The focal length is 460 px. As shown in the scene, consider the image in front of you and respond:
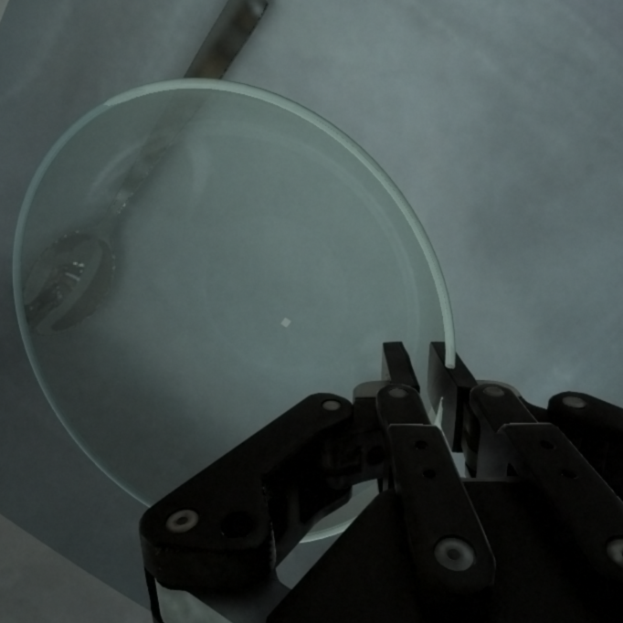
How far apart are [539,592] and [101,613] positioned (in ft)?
0.698

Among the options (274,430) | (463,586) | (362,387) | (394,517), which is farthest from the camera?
(362,387)

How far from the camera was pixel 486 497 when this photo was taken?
0.088 meters

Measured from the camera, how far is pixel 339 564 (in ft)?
0.246

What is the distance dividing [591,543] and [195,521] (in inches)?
2.49

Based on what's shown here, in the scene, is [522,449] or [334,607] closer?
[334,607]

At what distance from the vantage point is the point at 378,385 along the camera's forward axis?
139 mm

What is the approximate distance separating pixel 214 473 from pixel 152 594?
0.023m

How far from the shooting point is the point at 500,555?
2.94 inches

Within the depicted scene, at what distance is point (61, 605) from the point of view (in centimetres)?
20.6

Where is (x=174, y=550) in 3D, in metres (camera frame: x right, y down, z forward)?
(-0.022, 0.039, 0.077)

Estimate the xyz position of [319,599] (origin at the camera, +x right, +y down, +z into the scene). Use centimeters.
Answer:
(0.1, 4.2, 6.9)

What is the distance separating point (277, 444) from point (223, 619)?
0.115ft

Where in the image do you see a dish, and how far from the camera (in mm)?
(451, 354), 142 mm

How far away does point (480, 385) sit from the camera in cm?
12.6

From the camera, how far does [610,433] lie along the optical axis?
0.106m

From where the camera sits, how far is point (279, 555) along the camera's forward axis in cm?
10.4

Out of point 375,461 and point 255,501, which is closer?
point 255,501
